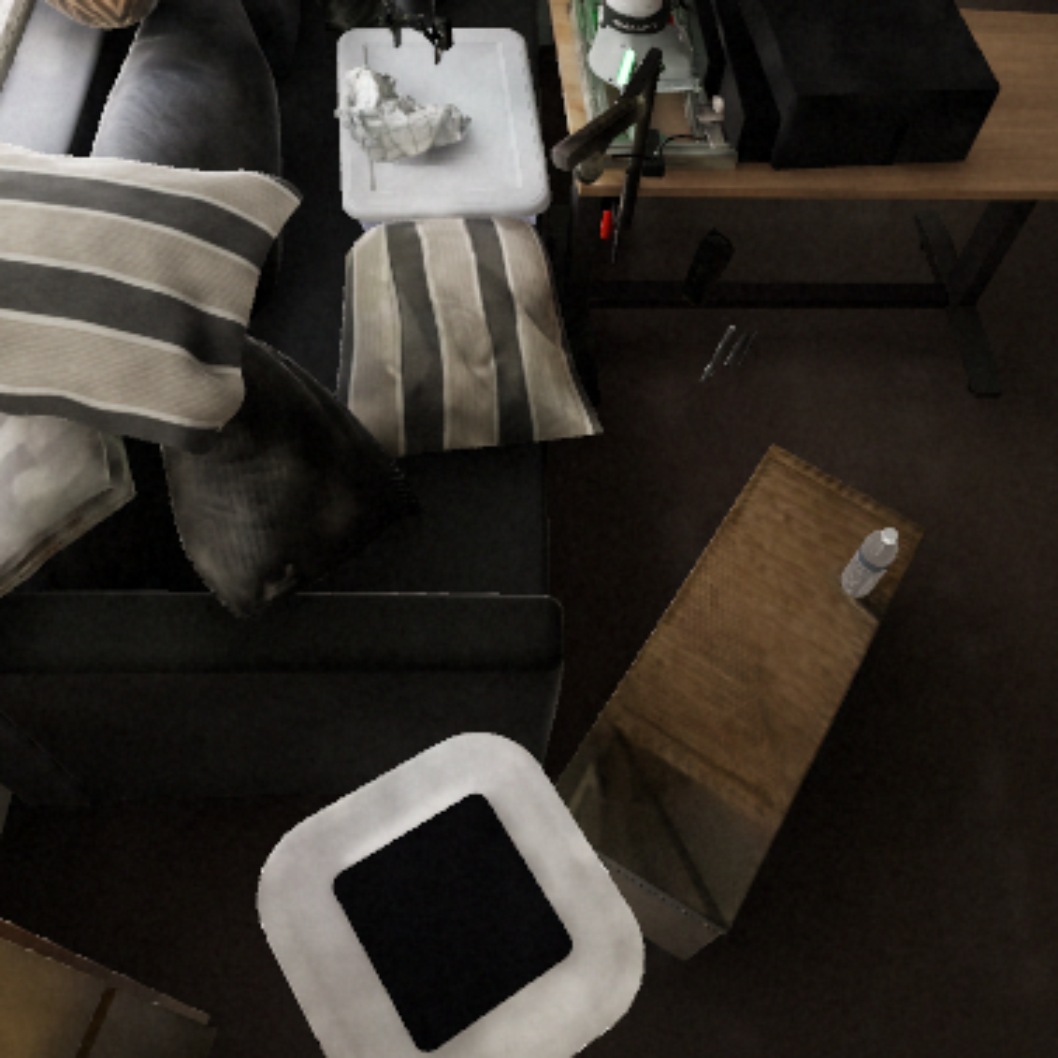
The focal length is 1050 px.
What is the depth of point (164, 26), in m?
1.937
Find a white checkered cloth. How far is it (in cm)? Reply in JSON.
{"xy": [422, 127], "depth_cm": 210.9}
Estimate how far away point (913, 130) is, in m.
2.074
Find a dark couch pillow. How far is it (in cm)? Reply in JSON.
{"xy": [265, 517], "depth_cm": 148.6}
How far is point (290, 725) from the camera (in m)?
1.701
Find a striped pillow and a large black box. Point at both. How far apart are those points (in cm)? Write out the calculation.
Striped pillow: pixel (32, 282), depth ~ 133.6 cm
Large black box: pixel (848, 82), depth ~ 196.8 cm
Difference across the image ~ 125.4 cm
Depth difference = 196.8 - 133.6 = 63.2 cm
Distance = sqrt(difference across the image**2 + depth difference**2) = sqrt(125.4**2 + 63.2**2) = 140.4 cm
